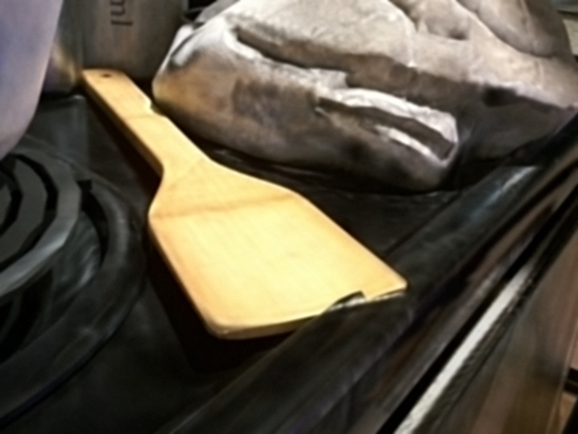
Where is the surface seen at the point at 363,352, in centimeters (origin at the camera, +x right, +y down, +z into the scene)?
(1.9, 3.4, 17.1)

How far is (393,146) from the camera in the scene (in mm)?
290

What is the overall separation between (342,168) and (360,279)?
118 mm

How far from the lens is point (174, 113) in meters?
0.357

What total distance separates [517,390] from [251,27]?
0.234m

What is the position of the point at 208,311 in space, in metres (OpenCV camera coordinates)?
(-0.021, 0.025, 0.181)

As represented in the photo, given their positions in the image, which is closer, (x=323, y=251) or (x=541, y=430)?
(x=323, y=251)

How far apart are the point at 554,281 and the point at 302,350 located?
0.250m

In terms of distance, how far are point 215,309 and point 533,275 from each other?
0.681ft

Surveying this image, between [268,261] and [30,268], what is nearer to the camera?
[30,268]

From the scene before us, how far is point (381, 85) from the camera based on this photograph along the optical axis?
0.294 metres

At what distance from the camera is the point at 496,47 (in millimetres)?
293

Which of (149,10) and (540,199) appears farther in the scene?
(149,10)

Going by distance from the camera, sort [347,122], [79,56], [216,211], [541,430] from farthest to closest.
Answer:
1. [541,430]
2. [79,56]
3. [347,122]
4. [216,211]

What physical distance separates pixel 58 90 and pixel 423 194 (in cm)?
22.0

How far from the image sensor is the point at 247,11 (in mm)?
321

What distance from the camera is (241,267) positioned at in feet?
0.677

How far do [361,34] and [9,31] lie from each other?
0.149m

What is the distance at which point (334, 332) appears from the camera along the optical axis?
6.89 inches

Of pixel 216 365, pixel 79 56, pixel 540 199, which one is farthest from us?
pixel 79 56

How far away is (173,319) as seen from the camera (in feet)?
0.652

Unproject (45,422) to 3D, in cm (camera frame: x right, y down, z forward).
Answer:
(-5.6, 4.7, 15.7)

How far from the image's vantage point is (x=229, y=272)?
0.667 feet
